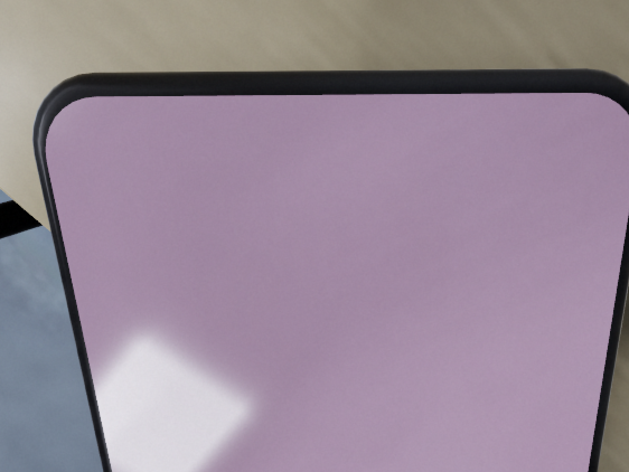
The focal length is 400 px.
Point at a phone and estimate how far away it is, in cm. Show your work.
Pixel: (310, 319)
Edge pixels: (75, 342), (618, 342)
Apparent size = 618 - 75 = 543 px
Physical size ≈ 7.2 cm
Distance = focal length * physical size / apparent size = 400 * 7.2 / 543 = 5.3 cm
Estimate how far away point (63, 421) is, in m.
1.084
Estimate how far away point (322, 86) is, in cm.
4.5
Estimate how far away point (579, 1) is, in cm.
8.9
